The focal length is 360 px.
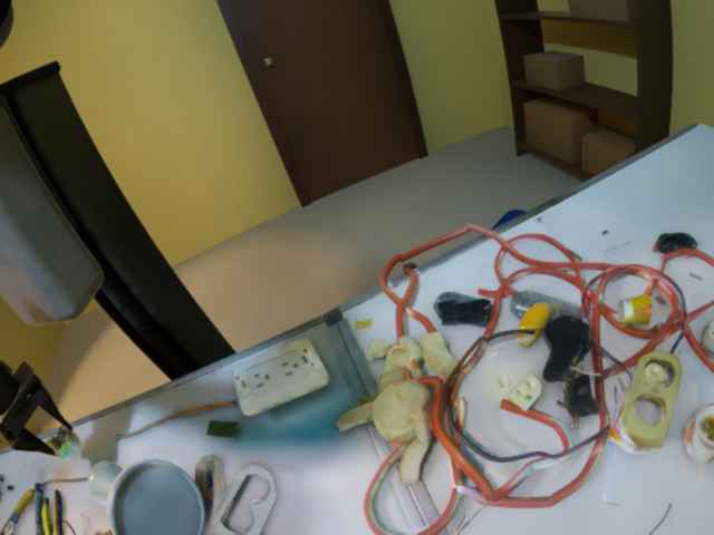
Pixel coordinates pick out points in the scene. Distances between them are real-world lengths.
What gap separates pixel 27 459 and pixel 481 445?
764 millimetres

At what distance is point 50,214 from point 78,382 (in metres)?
2.092

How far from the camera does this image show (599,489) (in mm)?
220

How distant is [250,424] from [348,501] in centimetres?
15.7

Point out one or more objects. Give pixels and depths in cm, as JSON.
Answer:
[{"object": "white wall outlet", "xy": [266, 391], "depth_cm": 39.3}, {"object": "double socket housing", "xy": [664, 365], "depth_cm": 25.6}, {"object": "orange cord", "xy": [451, 446], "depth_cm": 27.8}, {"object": "black electrical connector", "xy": [562, 348], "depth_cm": 32.1}, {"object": "short translucent cylinder", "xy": [66, 450], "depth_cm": 30.7}]

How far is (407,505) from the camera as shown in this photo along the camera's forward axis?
0.897 feet

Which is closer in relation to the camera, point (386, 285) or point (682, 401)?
point (682, 401)

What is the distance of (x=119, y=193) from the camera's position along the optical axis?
0.480m

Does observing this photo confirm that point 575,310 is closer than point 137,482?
No

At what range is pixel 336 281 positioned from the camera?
174.4cm

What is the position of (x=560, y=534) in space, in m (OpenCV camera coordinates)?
(0.167, 0.219, 0.207)

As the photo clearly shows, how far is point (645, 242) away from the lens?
393 millimetres

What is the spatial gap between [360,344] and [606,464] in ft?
1.003

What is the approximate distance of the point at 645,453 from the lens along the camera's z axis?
0.219 metres

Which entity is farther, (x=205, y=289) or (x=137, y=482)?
(x=205, y=289)

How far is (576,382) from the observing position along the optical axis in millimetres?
288

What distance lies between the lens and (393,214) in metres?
2.052

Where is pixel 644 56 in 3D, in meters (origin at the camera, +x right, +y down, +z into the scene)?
(1.163, -0.856, 0.960)
